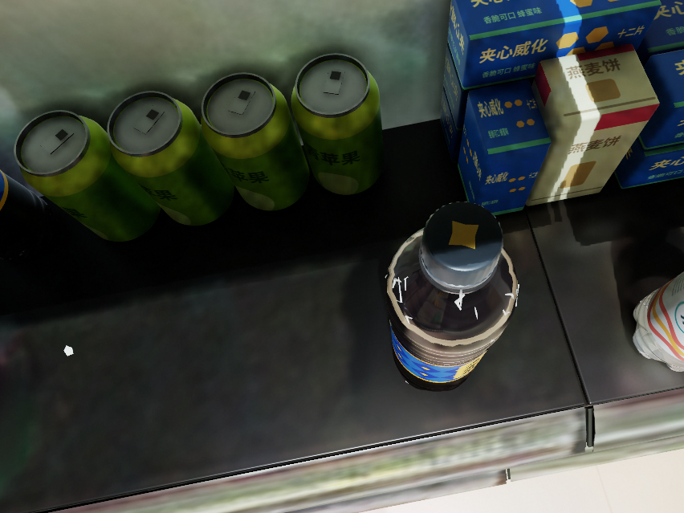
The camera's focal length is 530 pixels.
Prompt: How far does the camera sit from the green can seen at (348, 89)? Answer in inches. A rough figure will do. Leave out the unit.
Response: 15

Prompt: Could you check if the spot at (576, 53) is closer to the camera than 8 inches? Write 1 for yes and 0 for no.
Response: 0

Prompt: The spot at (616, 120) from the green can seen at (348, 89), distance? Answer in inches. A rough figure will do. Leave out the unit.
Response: 7

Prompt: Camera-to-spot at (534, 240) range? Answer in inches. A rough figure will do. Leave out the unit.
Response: 17

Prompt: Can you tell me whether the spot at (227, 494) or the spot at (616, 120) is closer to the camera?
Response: spot at (616, 120)

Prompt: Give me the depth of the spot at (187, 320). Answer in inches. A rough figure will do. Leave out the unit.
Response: 18

